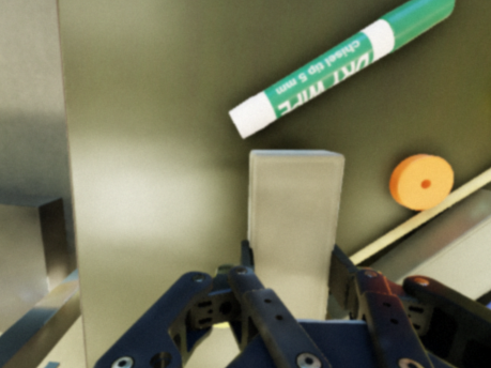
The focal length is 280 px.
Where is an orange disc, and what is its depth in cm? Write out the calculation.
Location: (435, 177)
Edge pixels: (421, 154), (421, 209)
Span in pixels = 209 - 154 = 55 px
Real span ≈ 3.4 cm
Depth = focal length · real span / span in pixels = 280 · 3.4 / 55 = 17.3 cm
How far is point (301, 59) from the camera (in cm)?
16.0
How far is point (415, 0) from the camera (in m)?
0.139
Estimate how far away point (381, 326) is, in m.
0.083
